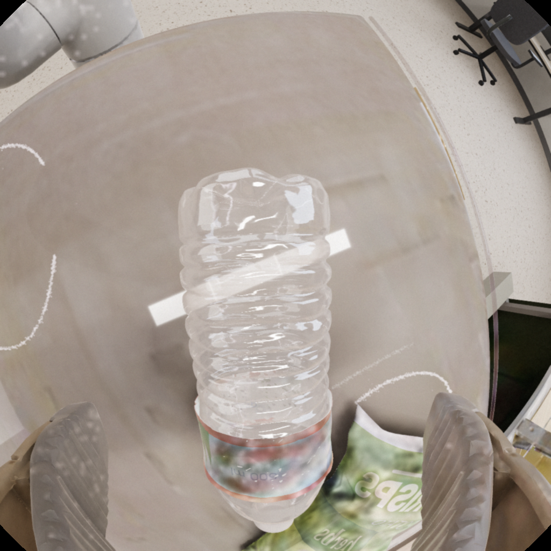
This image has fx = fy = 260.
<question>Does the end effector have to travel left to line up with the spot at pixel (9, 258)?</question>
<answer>Yes.</answer>
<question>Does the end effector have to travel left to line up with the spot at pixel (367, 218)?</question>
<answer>No.</answer>
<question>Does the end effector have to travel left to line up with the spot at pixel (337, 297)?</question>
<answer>No.</answer>
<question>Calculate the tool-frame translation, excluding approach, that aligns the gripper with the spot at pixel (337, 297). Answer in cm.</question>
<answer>4.2 cm to the right, then 3.2 cm up.</answer>
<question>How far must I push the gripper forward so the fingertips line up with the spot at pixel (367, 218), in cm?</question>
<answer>7.9 cm.</answer>
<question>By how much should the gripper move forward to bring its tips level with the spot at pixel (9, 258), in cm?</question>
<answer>2.7 cm.</answer>
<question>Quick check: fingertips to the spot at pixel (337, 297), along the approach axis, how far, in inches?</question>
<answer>2.8 in.</answer>
